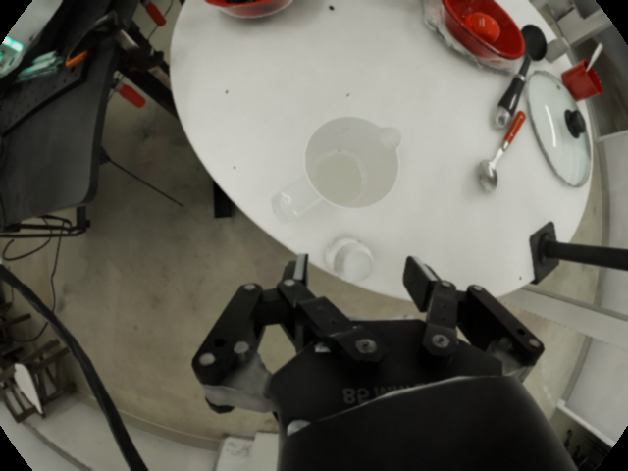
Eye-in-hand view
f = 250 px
Input: Depth-wise, the metal spoon near (490, 170) or the white shaker near (351, 257): which comes first?
Output: The white shaker.
Input: I'm trying to tell which is farther from the camera, the black serving spoon near (535, 53) or the chair near (55, 357).
Output: The chair.
Input: How far off is the glass pot lid near (564, 116) from whoever took this picture?
Output: Roughly 26.3 cm.
